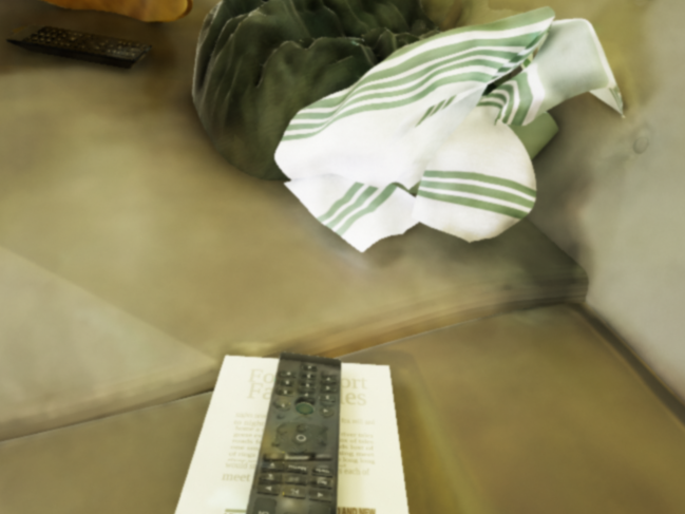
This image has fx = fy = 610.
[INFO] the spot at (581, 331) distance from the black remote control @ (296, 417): 31.9 cm
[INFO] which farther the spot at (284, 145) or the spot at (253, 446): the spot at (284, 145)
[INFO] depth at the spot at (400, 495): 34.3 cm
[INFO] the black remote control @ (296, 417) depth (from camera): 37.6 cm
